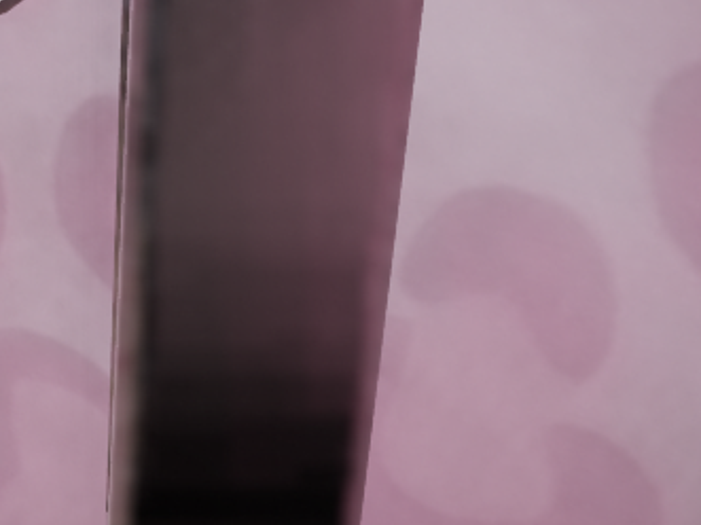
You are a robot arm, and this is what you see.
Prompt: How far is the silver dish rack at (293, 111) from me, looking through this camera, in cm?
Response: 5.1

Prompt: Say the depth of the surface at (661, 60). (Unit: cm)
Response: 19.2

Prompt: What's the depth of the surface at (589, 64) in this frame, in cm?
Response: 19.7

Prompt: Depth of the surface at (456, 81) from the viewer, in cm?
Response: 20.6

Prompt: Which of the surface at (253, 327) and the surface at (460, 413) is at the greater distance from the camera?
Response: surface at (460, 413)

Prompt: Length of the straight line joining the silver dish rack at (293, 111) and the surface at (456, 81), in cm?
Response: 15.8

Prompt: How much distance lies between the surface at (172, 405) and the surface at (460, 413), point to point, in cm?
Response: 17.1

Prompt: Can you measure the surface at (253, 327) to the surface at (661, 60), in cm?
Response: 15.0

